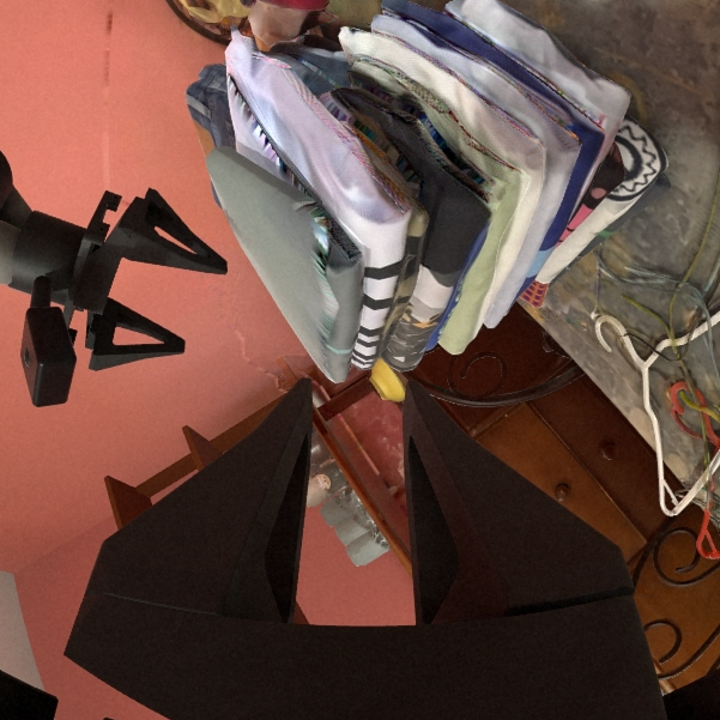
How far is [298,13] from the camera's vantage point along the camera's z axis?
0.45m

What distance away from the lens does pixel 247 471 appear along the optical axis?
0.227 ft

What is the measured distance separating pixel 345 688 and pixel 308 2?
1.568 ft

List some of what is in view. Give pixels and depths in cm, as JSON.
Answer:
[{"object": "folded grey shirt", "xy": [325, 319], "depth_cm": 26.4}]

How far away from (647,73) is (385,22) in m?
0.18

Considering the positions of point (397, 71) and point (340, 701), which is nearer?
point (340, 701)

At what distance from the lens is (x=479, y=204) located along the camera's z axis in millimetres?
203

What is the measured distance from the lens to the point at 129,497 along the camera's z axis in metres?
1.39

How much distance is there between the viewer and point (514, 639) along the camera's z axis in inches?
1.61

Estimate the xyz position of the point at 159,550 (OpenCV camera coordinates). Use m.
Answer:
(-0.025, 0.024, 0.048)

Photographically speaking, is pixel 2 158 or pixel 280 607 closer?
pixel 280 607

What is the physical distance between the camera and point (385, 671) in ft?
0.13

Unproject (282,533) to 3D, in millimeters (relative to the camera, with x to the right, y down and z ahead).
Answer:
(-18, 41, 98)

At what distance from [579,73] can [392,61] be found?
0.12 meters

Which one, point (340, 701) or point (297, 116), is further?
point (297, 116)

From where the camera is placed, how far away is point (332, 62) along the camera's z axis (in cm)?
38.0

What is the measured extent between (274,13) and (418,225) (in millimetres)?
499

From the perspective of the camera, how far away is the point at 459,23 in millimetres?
219
